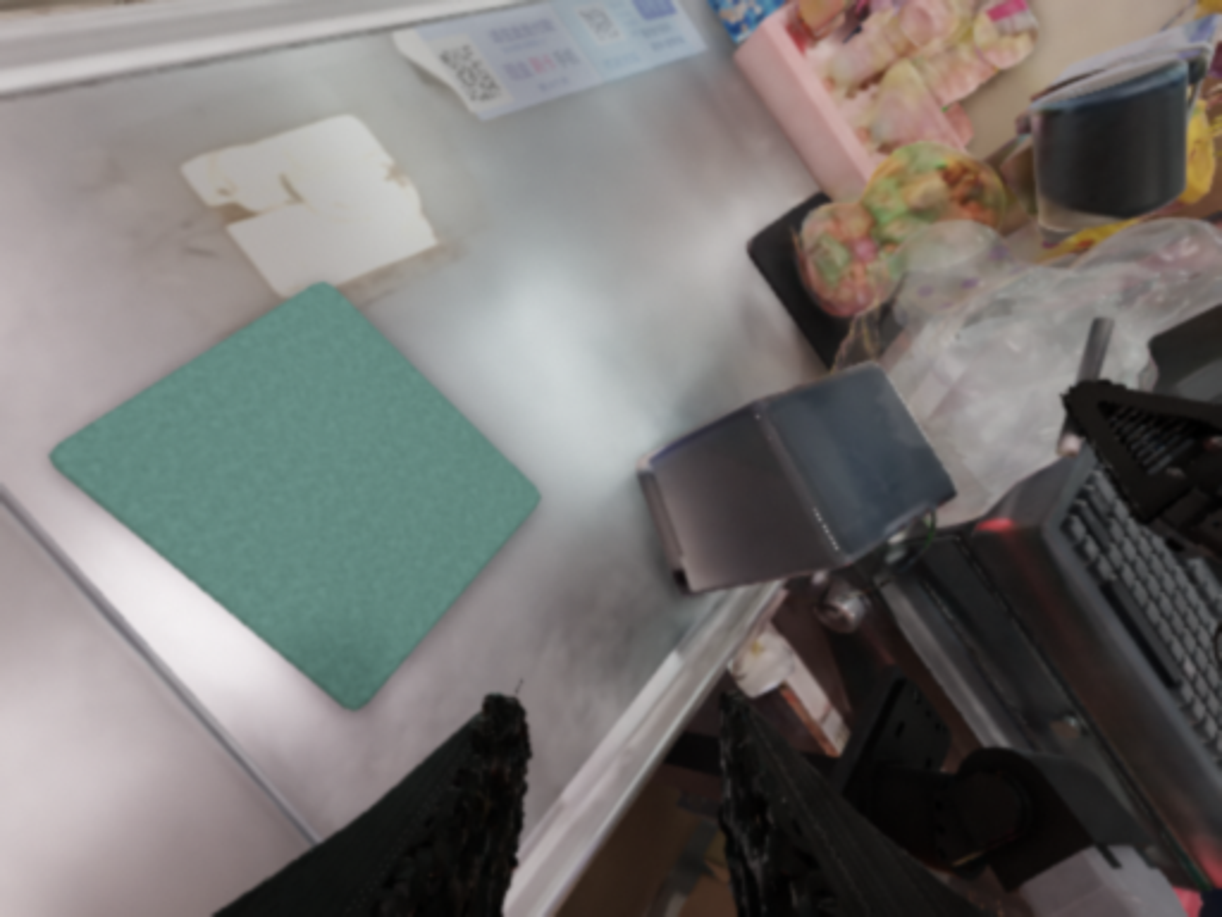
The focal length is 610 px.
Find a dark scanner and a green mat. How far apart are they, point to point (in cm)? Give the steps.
Dark scanner: pixel (819, 462), depth ≈ 33.4 cm
Green mat: pixel (318, 540), depth ≈ 31.3 cm
Difference in the image plane ≈ 26.9 cm
Depth difference = 33.4 - 31.3 = 2.1 cm
Straight-line distance = √(difference in the image plane² + depth difference²) = √(26.9² + 2.1²) = 27.0 cm
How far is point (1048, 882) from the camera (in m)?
0.334
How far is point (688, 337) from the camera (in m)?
0.498
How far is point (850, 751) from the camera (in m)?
0.470
